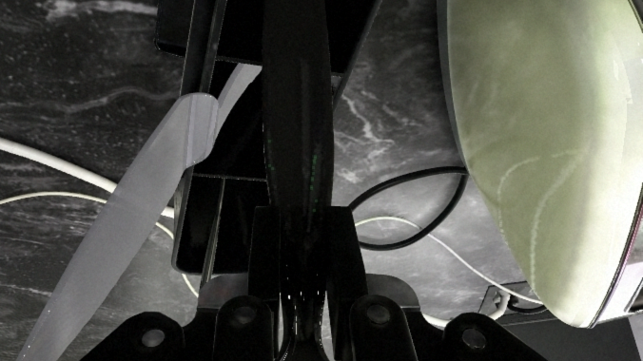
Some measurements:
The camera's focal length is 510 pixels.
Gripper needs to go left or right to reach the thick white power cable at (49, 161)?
left
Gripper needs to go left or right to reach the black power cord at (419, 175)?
right
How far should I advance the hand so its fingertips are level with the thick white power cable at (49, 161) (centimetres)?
20.9 cm
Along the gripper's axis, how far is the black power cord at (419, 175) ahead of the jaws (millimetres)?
234 mm
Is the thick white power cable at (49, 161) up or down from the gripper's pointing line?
down
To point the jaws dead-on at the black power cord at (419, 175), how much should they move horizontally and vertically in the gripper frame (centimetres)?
right by 11.0 cm and down by 12.4 cm
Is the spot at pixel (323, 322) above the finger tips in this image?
no
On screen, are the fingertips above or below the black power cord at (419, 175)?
below
